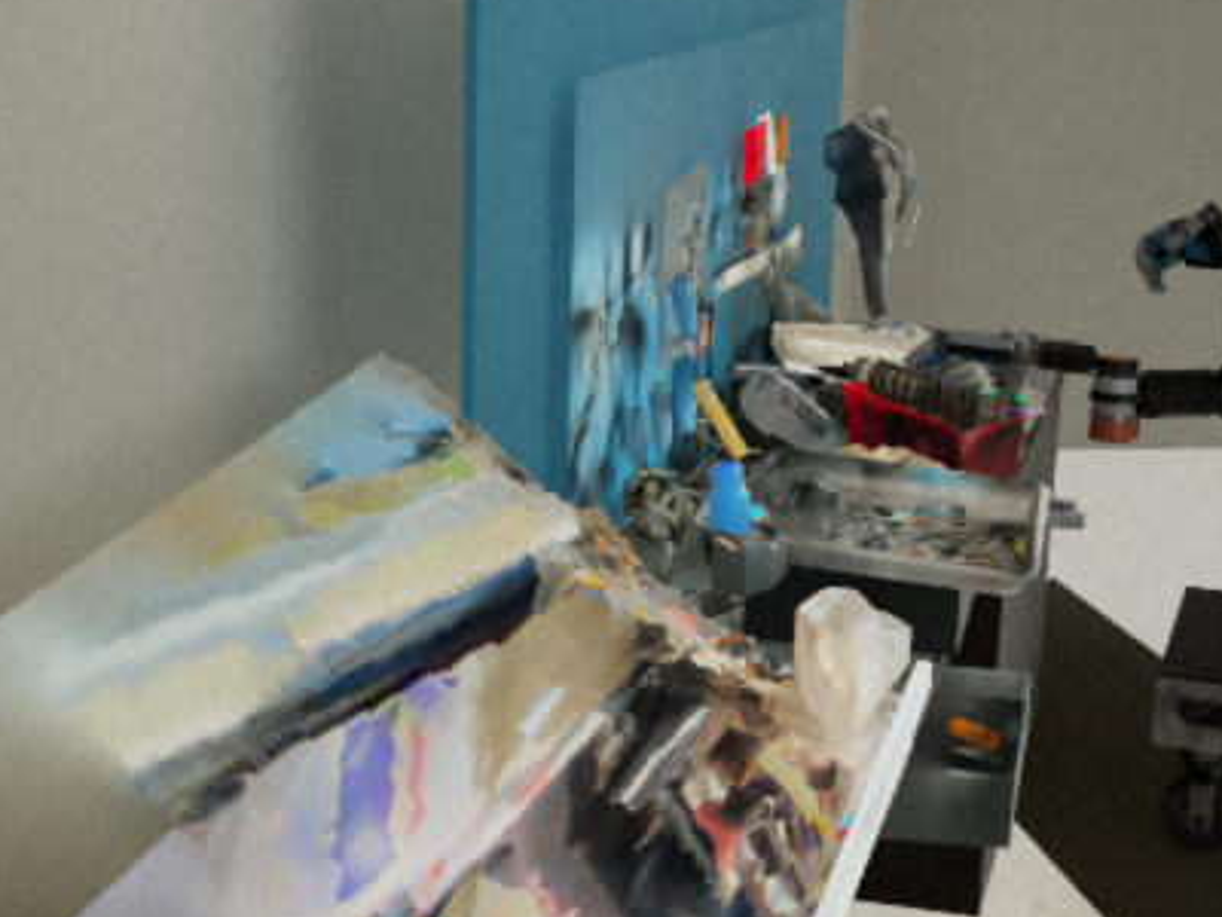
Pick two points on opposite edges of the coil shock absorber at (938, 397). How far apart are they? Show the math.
Real size ~ 27.7 cm
Endpoints: (843, 364), (1007, 421)
Apparent size = sqrt((1007 - 843)**2 + (421 - 364)**2) = 174 px
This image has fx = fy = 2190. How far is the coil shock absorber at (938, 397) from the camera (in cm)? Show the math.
Depth = focal length * real size / apparent size = 2190 * 27.7 / 174 = 348.6 cm
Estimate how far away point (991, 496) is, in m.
2.799
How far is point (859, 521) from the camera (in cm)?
274.3
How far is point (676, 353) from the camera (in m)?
3.098
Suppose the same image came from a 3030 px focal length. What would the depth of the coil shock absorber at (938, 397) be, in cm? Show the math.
Depth = focal length * real size / apparent size = 3030 * 27.7 / 174 = 482.4 cm
